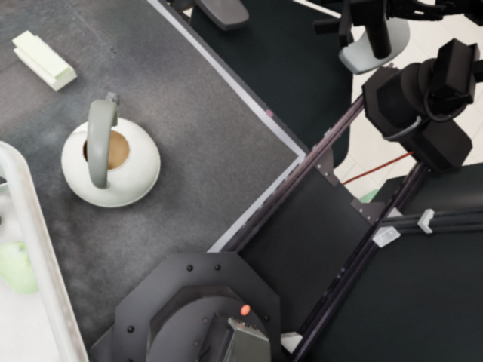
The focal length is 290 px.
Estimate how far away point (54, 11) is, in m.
0.44
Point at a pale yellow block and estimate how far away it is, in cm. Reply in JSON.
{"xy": [50, 62], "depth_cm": 38.8}
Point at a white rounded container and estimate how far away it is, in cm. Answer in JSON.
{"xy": [118, 150], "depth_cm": 40.6}
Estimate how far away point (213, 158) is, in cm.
45.4
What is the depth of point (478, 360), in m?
0.25
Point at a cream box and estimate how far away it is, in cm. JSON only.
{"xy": [72, 75], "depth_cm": 41.6}
